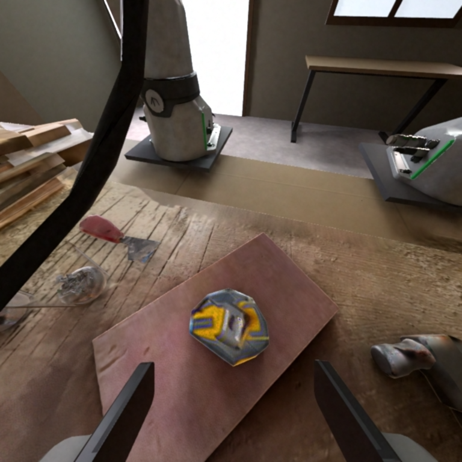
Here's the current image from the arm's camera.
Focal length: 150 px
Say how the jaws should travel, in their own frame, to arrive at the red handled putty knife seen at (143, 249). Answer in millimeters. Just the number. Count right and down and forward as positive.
(-133, -51, 128)

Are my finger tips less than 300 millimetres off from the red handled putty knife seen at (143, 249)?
Yes.

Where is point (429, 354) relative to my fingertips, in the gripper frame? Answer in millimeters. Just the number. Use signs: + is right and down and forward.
(190, 39, 49)

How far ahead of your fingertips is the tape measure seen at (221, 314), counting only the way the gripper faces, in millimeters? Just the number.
53

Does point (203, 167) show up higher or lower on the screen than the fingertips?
Higher.

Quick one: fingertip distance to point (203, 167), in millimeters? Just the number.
348

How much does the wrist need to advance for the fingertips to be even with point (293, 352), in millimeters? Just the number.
62

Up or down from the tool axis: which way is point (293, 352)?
down

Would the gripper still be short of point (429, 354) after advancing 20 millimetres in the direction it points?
Yes.

